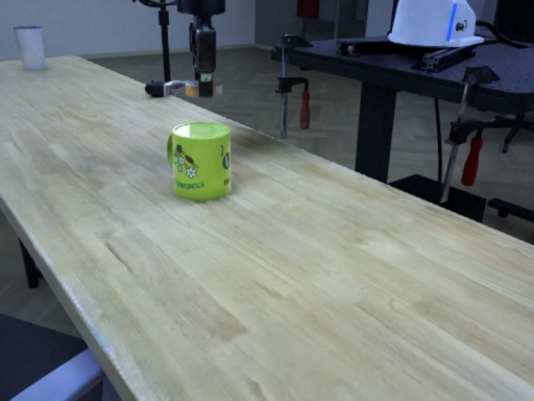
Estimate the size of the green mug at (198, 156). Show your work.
Real span ~ 12.2 cm
Edges: (198, 122), (198, 200)
Apparent span = 200 - 122 = 78 px
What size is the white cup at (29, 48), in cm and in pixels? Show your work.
Real span ~ 13.4 cm
Edges: (27, 26), (31, 69)
Apparent span = sqrt((31 - 27)**2 + (69 - 26)**2) = 43 px
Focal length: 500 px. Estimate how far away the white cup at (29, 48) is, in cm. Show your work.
Distance = focal length * real span / apparent span = 500 * 13.4 / 43 = 155.8 cm
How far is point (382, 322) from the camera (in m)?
0.49
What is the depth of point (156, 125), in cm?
108.4
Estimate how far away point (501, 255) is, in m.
0.61
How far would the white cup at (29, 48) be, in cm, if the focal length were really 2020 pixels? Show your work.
Distance = focal length * real span / apparent span = 2020 * 13.4 / 43 = 629.5 cm
